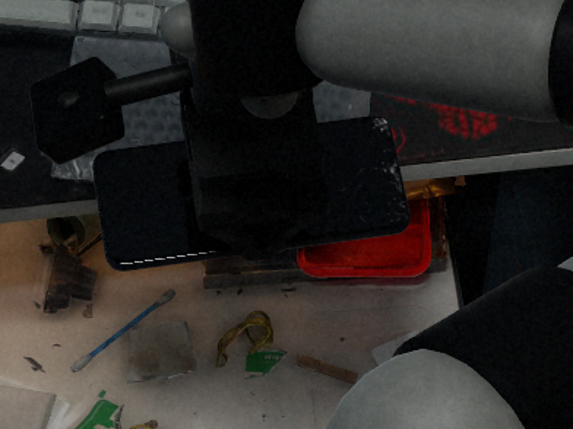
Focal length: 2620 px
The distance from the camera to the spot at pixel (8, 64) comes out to 1.53 m.
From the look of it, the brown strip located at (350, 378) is 1.58 m from the camera.
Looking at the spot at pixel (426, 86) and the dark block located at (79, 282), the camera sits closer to the spot at pixel (426, 86).
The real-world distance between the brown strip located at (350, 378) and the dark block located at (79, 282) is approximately 0.18 m.
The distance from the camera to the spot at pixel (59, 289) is 1.61 m.
